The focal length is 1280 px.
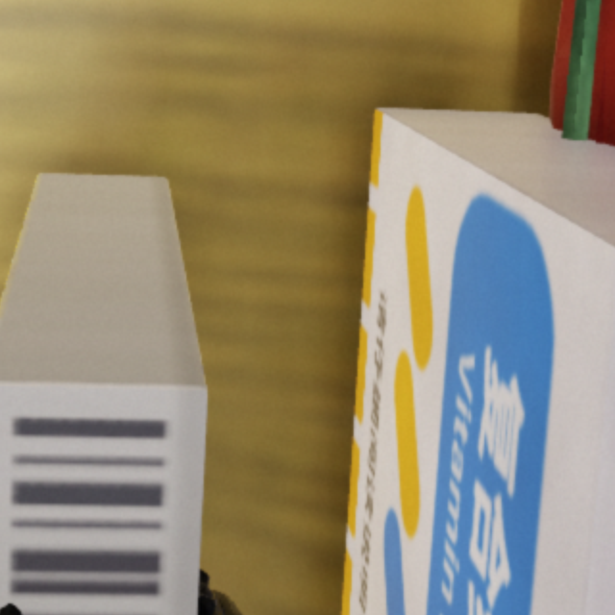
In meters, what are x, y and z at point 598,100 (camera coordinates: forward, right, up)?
(0.134, 0.030, 0.021)

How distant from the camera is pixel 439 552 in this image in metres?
0.125

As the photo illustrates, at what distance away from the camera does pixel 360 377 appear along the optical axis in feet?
0.540

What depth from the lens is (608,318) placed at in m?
0.084

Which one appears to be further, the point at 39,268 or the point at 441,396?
the point at 441,396

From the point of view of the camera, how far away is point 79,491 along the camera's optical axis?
0.079 meters

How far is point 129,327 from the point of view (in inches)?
3.45

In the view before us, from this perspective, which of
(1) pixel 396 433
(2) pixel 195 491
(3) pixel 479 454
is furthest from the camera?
(1) pixel 396 433

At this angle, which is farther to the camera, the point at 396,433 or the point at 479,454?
the point at 396,433

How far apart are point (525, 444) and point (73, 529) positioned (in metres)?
0.037

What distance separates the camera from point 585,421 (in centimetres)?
8.8

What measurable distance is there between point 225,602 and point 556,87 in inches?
3.05

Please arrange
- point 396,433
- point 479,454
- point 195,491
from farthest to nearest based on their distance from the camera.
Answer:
point 396,433 > point 479,454 > point 195,491

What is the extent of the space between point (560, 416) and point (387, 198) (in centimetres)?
6.1

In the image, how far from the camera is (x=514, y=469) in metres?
0.103

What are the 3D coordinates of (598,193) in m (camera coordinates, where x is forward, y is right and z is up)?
(0.103, 0.023, 0.009)

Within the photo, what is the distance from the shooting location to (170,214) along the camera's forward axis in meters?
0.120

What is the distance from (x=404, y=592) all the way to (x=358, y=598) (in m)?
0.026

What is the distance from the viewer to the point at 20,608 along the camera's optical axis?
0.081 metres

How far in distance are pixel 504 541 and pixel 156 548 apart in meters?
0.035

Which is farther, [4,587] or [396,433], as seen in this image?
[396,433]

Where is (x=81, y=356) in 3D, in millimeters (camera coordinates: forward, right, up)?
(82, -14, -3)
